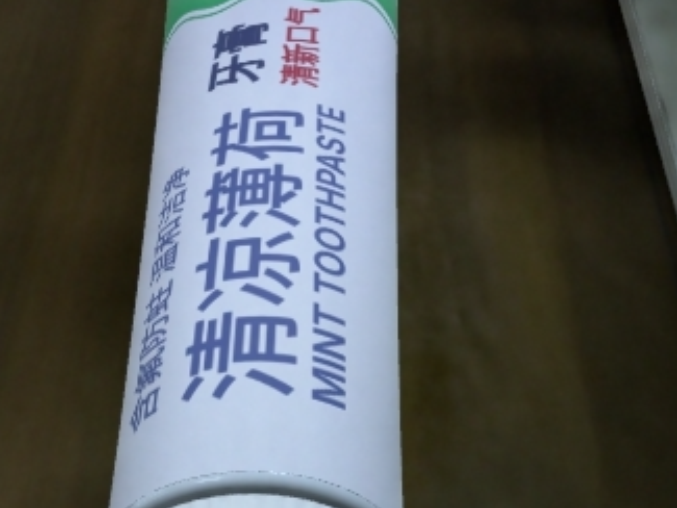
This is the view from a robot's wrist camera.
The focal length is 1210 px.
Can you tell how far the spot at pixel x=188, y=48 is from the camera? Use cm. The depth is 16.2 centimetres.
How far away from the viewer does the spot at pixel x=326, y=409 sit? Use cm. Estimated at 11.0 centimetres.
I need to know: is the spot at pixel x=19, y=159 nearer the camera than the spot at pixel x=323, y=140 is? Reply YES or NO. NO
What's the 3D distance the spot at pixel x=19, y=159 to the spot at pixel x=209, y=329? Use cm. Just about 35.8 centimetres.
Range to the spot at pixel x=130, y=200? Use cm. 44.1 centimetres from the camera.
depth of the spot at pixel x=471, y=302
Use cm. Looks like 41.0 centimetres.
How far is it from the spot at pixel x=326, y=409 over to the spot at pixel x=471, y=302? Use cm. Close to 30.4 centimetres.
